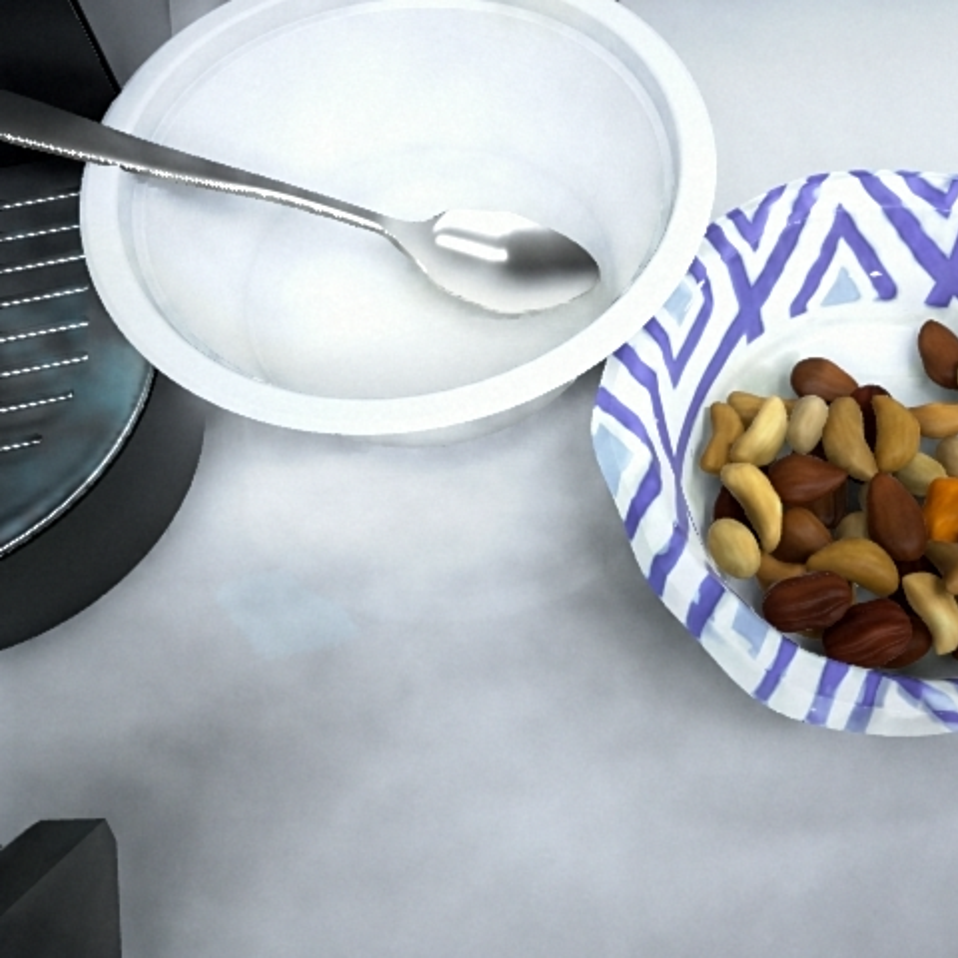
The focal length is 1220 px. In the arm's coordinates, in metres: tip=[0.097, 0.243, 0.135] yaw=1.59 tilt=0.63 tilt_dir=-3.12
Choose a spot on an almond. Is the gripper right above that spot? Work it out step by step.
Almond: pixel (943, 364)
Spot straight below the gripper: below the image
Offset right in the image ≈ 0.081 m
Offset up in the image ≈ 0.160 m
Image right, in the arm's axes = (cos(yaw), sin(yaw)) = (cos(1.59), sin(1.59)) = (-0.019, 1.000)
Image up, in the arm's axes = (-sin(yaw), cos(yaw)) = (-1.000, -0.019)
Move = offset right × image right + offset up × image up = 0.081 × (-0.019, 1.000) + 0.160 × (-1.000, -0.019) = (-0.162, 0.078) m
Target = tip + move = (0.097, 0.243) + (-0.162, 0.078) = (-0.065, 0.321) m
Distance to move = √((-0.162)² + 0.078²) = 0.180 m
Lined up (within 0.02 m)? 0.180 ≥ 0.02, so no
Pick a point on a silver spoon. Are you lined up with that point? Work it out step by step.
Silver spoon: pixel (535, 262)
Spot straight below the gripper: below the image
Offset right in the image ≈ -0.030 m
Offset up in the image ≈ 0.200 m
Image right, in the arm's axes = (cos(yaw), sin(yaw)) = (cos(1.59), sin(1.59)) = (-0.019, 1.000)
Image up, in the arm's axes = (-sin(yaw), cos(yaw)) = (-1.000, -0.019)
Move = offset right × image right + offset up × image up = -0.030 × (-0.019, 1.000) + 0.200 × (-1.000, -0.019) = (-0.199, -0.034) m
Target = tip + move = (0.097, 0.243) + (-0.199, -0.034) = (-0.102, 0.209) m
Distance to move = √((-0.199)² + (-0.034)²) = 0.202 m
Lined up (within 0.02 m)? 0.202 ≥ 0.02, so no
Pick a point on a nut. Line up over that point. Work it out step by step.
Nut: pixel (727, 537)
Spot straight below the gripper: below the image
Offset right in the image ≈ 0.021 m
Offset up in the image ≈ 0.106 m
Image right, in the arm's axes = (cos(yaw), sin(yaw)) = (cos(1.59), sin(1.59)) = (-0.019, 1.000)
Image up, in the arm's axes = (-sin(yaw), cos(yaw)) = (-1.000, -0.019)
Move = offset right × image right + offset up × image up = 0.021 × (-0.019, 1.000) + 0.106 × (-1.000, -0.019) = (-0.106, 0.019) m
Target = tip + move = (0.097, 0.243) + (-0.106, 0.019) = (-0.009, 0.262) m
Distance to move = √((-0.106)² + 0.019²) = 0.108 m
Already lined up (within 0.02 m)? 0.108 ≥ 0.02, so no
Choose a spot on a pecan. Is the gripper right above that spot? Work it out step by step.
Pecan: pixel (827, 601)
Spot straight below the gripper: below the image
Offset right in the image ≈ 0.044 m
Offset up in the image ≈ 0.088 m
Image right, in the arm's axes = (cos(yaw), sin(yaw)) = (cos(1.59), sin(1.59)) = (-0.019, 1.000)
Image up, in the arm's axes = (-sin(yaw), cos(yaw)) = (-1.000, -0.019)
Move = offset right × image right + offset up × image up = 0.044 × (-0.019, 1.000) + 0.088 × (-1.000, -0.019) = (-0.089, 0.042) m
Target = tip + move = (0.097, 0.243) + (-0.089, 0.042) = (0.008, 0.285) m
Distance to move = √((-0.089)² + 0.042²) = 0.098 m
Lined up (within 0.02 m)? 0.098 ≥ 0.02, so no
